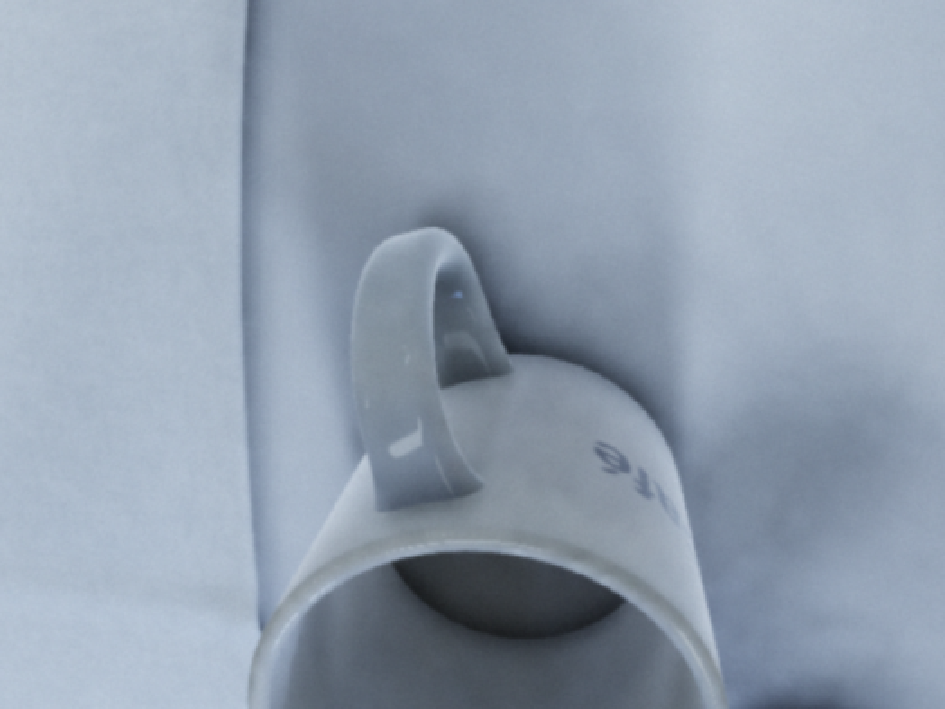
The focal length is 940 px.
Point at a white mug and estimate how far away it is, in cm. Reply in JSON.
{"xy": [565, 691], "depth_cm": 21.9}
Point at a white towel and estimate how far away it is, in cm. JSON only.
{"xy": [80, 190], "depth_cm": 21.1}
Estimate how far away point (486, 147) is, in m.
0.21
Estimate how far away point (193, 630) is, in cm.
24.9
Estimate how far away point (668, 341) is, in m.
0.23
